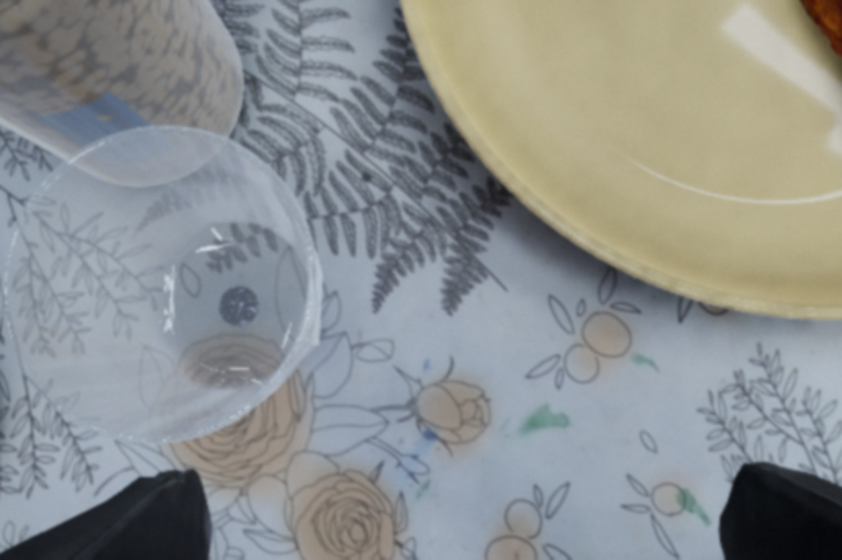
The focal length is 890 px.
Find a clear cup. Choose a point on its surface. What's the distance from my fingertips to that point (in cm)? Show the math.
Where the fingertips would meet: at (464, 448), depth ~ 9.6 cm
Clear cup: at (173, 310), depth ~ 23.0 cm
Ahead = object depth - fingertip depth = 23.0 - 9.6 = 13.4 cm
Right of the fingertips ~ -6.5 cm
Down from the fingertips ~ -0.4 cm
Distance = sqrt(ahead**2 + right**2 + down**2) = sqrt(13.4**2 + (-6.5)**2 + (-0.4)**2) = 14.9 cm
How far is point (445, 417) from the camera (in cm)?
23.0
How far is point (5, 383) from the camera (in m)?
0.24
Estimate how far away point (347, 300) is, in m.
0.24
